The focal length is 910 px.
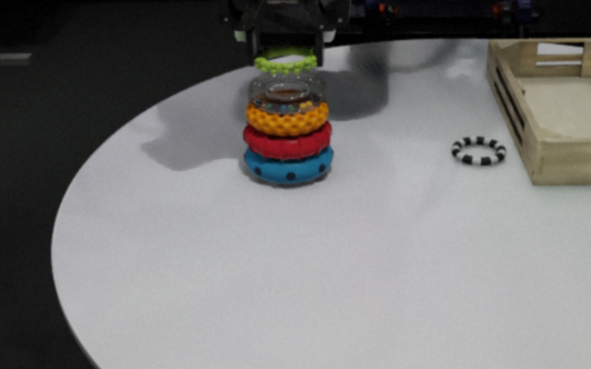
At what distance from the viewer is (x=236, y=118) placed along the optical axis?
3.687 feet

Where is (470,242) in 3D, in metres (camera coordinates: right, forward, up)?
(0.167, 0.868, -0.056)

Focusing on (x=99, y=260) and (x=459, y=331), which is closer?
(x=459, y=331)

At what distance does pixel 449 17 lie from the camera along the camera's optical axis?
1471 millimetres

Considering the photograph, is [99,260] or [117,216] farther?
[117,216]

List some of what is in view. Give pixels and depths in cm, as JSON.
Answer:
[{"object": "red ring", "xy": [257, 139], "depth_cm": 96.0}, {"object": "wooden tray", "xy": [589, 128], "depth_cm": 107.2}, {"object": "blue ring toy", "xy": [303, 166], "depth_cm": 96.0}, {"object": "knobbed green ring", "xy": [274, 50], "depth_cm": 96.0}, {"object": "clear ring toy", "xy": [317, 90], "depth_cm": 94.7}]

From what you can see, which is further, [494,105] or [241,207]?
[494,105]

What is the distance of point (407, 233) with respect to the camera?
0.88m

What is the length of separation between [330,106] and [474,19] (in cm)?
43.8

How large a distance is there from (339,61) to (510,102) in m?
0.30

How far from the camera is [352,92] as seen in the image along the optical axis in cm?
118.5

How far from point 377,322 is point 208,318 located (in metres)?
0.14

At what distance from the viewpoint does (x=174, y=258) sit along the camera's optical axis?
2.807 feet

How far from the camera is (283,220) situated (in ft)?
2.99

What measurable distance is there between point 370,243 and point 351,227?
0.04 metres

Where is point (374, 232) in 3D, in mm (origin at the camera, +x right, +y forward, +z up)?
(77, 887, -47)

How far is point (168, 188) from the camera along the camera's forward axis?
3.193 feet

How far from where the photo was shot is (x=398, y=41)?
1.34 m
